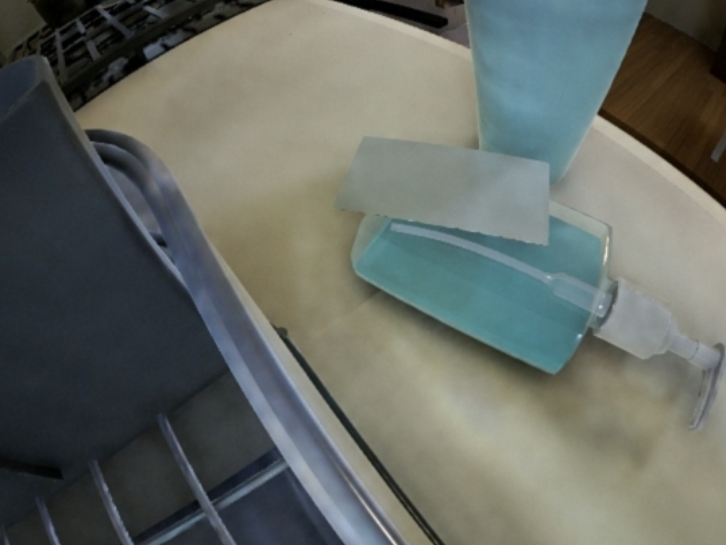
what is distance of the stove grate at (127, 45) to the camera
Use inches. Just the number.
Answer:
14.3
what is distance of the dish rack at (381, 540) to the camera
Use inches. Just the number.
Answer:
1.2
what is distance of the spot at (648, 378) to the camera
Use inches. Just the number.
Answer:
5.8
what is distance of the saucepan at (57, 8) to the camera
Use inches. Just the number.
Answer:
20.6
